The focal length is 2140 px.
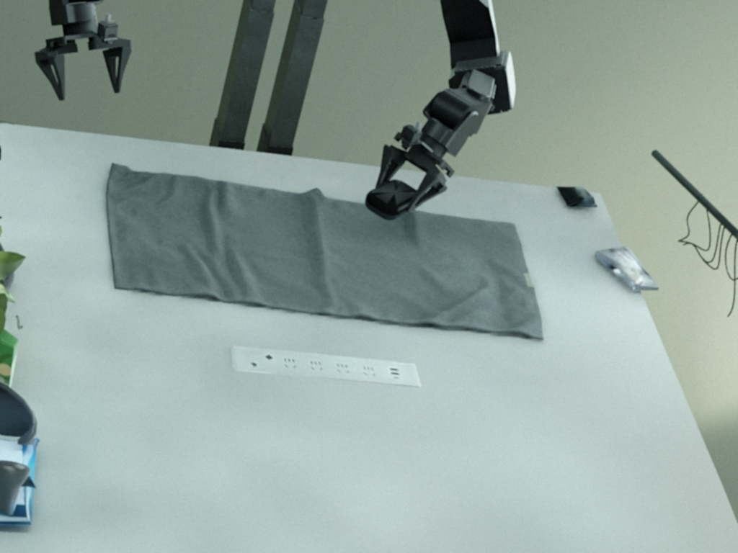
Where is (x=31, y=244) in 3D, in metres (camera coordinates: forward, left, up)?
(3.357, 0.531, 0.050)

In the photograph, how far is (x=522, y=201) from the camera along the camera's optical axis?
12.503 feet

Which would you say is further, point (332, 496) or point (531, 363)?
point (531, 363)

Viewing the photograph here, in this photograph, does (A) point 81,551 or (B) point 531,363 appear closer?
(A) point 81,551

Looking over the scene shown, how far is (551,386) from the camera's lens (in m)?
3.374

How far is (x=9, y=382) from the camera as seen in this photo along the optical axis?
9.852ft

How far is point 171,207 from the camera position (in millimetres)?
3523

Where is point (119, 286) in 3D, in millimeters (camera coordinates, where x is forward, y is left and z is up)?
(3315, 386, -15)

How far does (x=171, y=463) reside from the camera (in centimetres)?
301.0

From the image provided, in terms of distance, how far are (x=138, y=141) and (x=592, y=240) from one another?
81.2 centimetres

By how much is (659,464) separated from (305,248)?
2.257 feet

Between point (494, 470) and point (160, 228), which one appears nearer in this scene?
point (494, 470)

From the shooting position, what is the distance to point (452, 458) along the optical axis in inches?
124.70

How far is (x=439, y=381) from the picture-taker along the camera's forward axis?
331.4cm

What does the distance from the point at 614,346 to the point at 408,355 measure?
1.223 ft

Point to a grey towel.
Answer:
(398,282)

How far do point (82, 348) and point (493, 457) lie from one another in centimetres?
63.3

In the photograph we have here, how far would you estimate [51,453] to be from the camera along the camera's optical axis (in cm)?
296.8

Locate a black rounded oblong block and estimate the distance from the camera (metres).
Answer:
[395, 204], 3.506 metres
